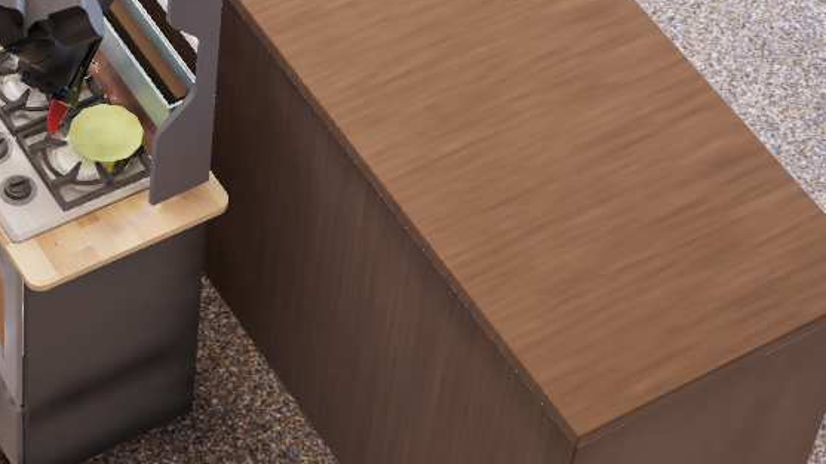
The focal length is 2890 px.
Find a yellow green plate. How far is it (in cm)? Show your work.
Location: (95, 140)
Endpoints: (69, 128), (142, 137)
Span in the image = √((142 − 69)² + (137 − 128)²) = 74 px
Physical span ≈ 9.5 cm
Distance from the camera = focal length × physical span ÷ span in the image = 2890 × 9.5 ÷ 74 = 371.0 cm
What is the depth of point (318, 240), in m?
3.869
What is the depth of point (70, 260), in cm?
365.6
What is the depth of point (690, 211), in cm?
357.7
